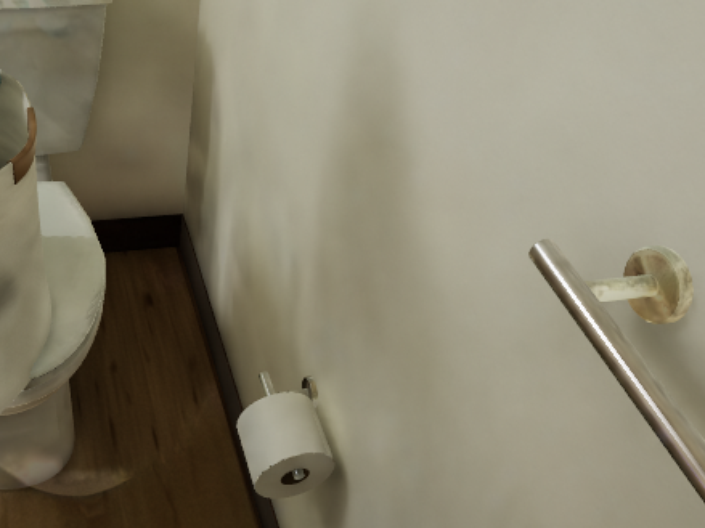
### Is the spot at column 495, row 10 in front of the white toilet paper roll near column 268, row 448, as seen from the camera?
yep

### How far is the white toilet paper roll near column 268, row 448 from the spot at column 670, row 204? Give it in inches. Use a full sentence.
The white toilet paper roll near column 268, row 448 and the spot at column 670, row 204 are 27.1 inches apart.

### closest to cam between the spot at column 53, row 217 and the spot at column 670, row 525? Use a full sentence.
In the comparison between the spot at column 53, row 217 and the spot at column 670, row 525, the closer to the camera is the spot at column 670, row 525.

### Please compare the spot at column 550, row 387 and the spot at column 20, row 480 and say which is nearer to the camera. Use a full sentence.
Between the spot at column 20, row 480 and the spot at column 550, row 387, the nearer to the camera turns out to be the spot at column 550, row 387.

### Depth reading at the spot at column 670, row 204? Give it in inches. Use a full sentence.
Relative to the camera, the spot at column 670, row 204 sits at a depth of 20.0 inches.

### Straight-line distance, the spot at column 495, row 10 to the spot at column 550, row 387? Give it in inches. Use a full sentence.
The distance from the spot at column 495, row 10 to the spot at column 550, row 387 is 12.4 inches.

